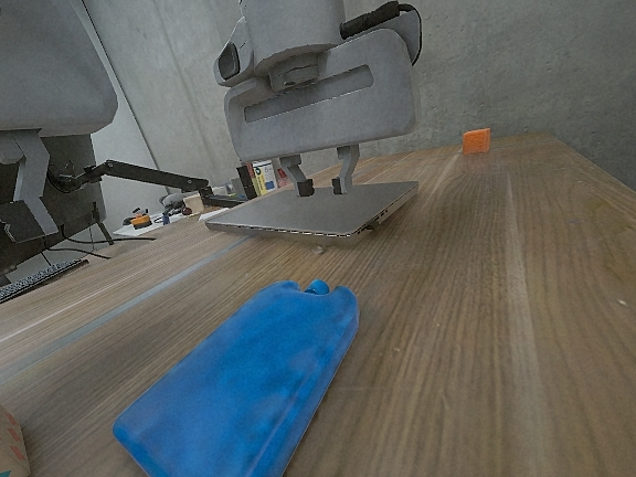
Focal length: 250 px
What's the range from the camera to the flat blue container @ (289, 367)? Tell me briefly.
Approximately 128 millimetres.
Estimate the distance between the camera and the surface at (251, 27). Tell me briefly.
I'd say 196 millimetres.
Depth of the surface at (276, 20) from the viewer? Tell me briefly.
I'd estimate 183 millimetres.
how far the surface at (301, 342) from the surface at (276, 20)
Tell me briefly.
Close to 227 millimetres.
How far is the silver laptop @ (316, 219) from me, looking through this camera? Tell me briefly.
Depth: 344 millimetres.
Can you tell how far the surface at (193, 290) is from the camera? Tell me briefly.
I'd estimate 279 millimetres.
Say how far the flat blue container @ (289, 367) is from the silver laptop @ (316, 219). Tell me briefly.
They're about 236 millimetres apart.
